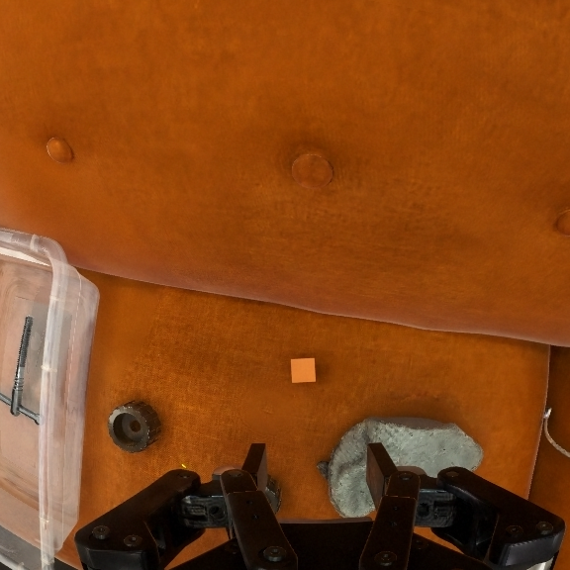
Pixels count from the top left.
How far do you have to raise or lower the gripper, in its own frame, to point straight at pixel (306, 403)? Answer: Down by 3.0 cm
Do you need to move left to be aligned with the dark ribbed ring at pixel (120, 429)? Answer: Yes
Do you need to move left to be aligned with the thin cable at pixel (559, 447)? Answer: No
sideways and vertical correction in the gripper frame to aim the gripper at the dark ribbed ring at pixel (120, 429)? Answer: Left by 22.7 cm, down by 7.1 cm
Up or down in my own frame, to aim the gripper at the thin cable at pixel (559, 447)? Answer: Down
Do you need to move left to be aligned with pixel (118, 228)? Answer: Yes
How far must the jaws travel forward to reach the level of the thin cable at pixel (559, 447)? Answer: Approximately 18.1 cm
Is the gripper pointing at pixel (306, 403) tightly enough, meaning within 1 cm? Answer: No
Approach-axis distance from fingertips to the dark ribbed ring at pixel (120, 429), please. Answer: Approximately 20.5 cm
